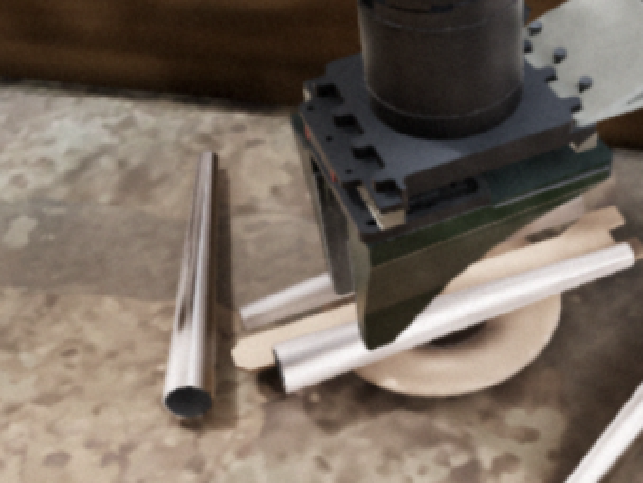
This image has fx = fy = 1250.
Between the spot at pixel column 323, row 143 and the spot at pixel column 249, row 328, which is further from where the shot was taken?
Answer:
the spot at pixel column 249, row 328
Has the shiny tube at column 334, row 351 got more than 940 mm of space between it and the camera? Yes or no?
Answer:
no
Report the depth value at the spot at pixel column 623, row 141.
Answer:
about 602 mm
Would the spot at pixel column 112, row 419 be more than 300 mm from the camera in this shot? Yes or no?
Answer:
yes
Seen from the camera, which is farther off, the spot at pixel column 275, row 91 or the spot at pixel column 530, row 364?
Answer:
the spot at pixel column 275, row 91
